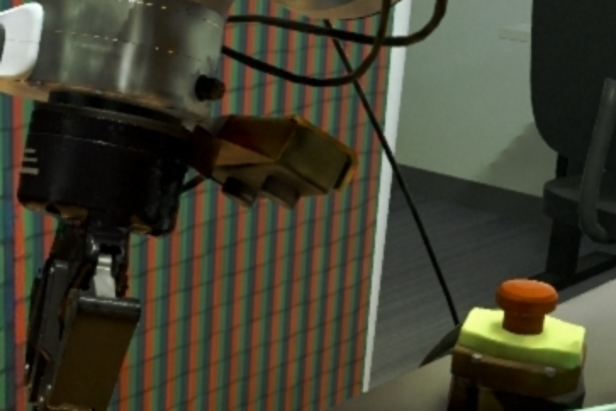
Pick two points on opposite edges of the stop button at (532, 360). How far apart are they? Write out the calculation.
Real size ≈ 8.5 cm
Endpoints: (455, 346), (583, 369)
Size in pixels = √((583 − 455)² + (369 − 346)²) = 130 px
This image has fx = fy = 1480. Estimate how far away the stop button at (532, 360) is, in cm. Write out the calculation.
Distance = focal length × real size ÷ size in pixels = 1480 × 8.5 ÷ 130 = 96.8 cm
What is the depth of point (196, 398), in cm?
170.5
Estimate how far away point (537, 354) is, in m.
0.964
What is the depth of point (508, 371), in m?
0.965
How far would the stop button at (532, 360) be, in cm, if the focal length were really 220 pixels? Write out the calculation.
Distance = focal length × real size ÷ size in pixels = 220 × 8.5 ÷ 130 = 14.4 cm
